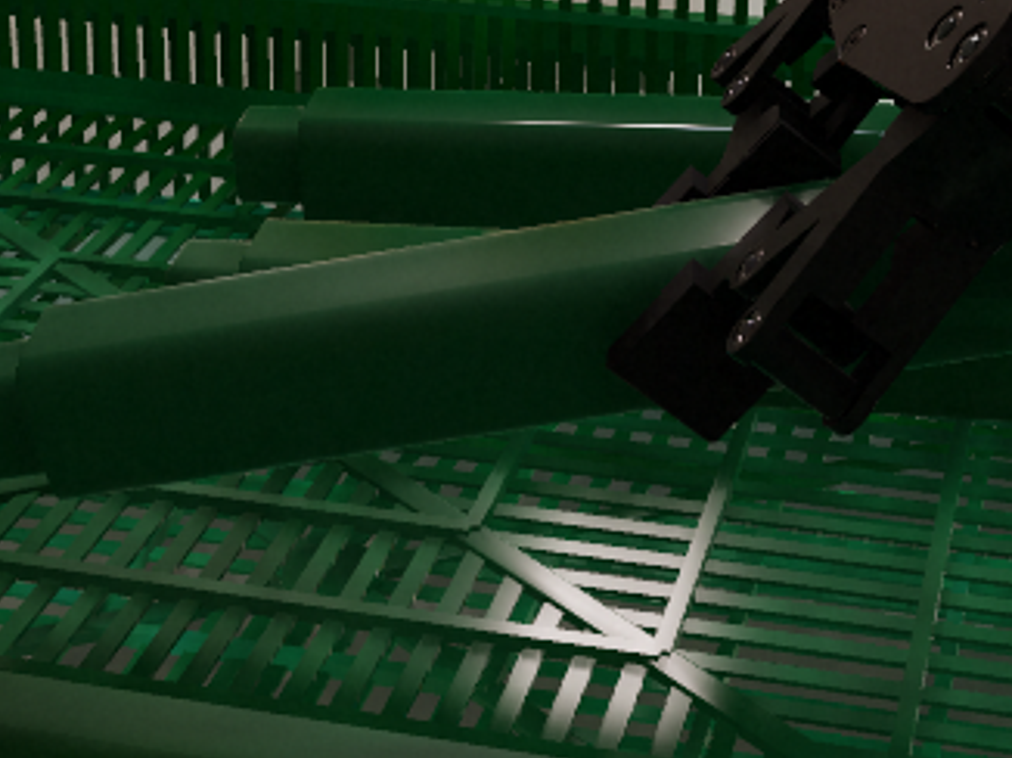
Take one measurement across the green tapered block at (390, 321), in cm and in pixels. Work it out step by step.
Physical size: about 2.8 cm
Opposite edges: (379, 252), (410, 446)
Apparent size = sqrt((410 - 379)^2 + (446 - 252)^2) = 196 px
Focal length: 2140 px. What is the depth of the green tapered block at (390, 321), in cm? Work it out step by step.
Depth = focal length * physical size / apparent size = 2140 * 2.8 / 196 = 30.6 cm
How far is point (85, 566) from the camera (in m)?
0.317
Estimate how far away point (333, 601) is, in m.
0.309
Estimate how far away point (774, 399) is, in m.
0.354
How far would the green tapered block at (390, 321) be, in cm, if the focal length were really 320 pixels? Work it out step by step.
Depth = focal length * physical size / apparent size = 320 * 2.8 / 196 = 4.6 cm
